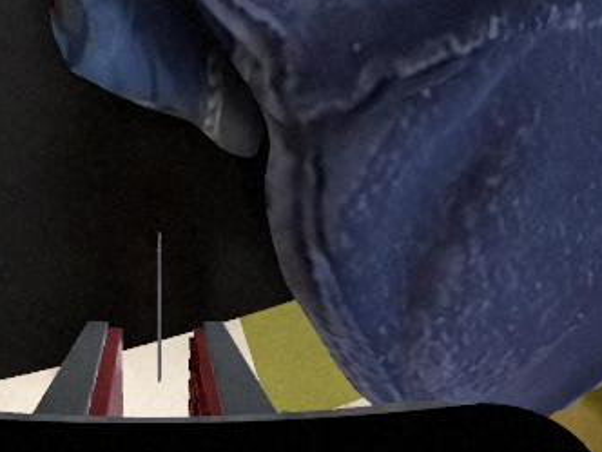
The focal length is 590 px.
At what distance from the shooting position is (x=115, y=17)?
104 millimetres

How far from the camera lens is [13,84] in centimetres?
11.4

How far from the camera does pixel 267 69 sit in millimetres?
106

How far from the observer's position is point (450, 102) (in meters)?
0.114

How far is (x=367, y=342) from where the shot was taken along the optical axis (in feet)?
0.445

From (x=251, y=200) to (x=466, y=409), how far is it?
0.395 feet

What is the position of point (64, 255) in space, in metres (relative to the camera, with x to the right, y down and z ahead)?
(-0.056, 0.008, 0.132)

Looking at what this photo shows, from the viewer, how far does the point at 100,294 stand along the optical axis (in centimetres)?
13.8

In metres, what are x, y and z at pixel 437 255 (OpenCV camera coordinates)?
(0.031, 0.007, 0.130)

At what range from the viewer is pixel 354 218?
0.389ft

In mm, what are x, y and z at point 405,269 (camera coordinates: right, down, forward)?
(23, 10, 131)

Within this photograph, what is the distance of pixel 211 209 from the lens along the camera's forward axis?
136 mm

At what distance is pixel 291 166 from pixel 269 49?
0.024 meters

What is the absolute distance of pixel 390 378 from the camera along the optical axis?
0.472 feet
